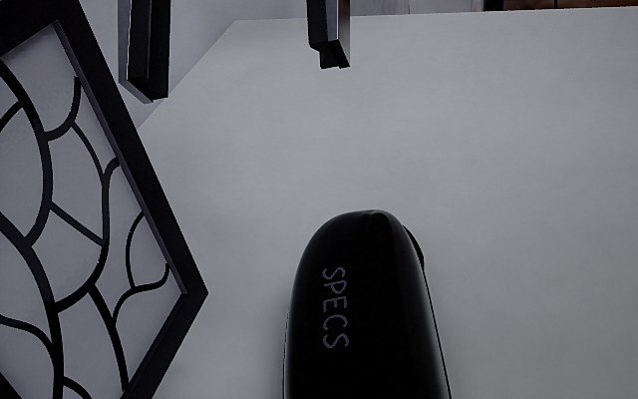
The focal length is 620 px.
Query: How distant is pixel (210,3) from pixel (572,32)? Give it in cm.
Result: 37.6 centimeters
Query: Pixel (438,120) — depth? Give it in cm.
Result: 49.4 centimeters
Query: Estimate how far from the lens pixel (9,331) is. Give it in cm.
Result: 19.0 centimeters
Query: Which is the more faraway one, pixel (572,32) or pixel (503,268)?
Result: pixel (572,32)
